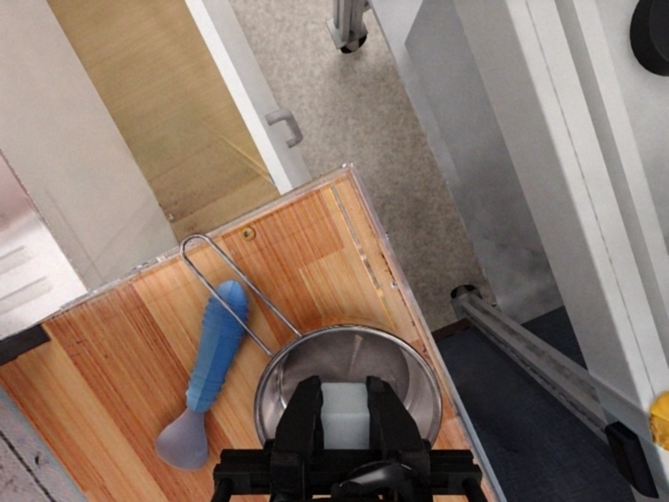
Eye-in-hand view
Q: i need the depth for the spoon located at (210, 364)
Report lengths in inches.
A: About 7 inches.
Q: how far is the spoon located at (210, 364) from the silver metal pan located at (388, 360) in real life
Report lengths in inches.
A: About 4 inches.
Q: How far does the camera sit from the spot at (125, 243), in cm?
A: About 18 centimeters.
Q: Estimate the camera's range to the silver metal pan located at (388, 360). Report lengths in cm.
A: About 17 centimeters.
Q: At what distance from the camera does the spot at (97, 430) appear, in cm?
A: About 18 centimeters.
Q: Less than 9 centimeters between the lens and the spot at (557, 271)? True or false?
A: False.
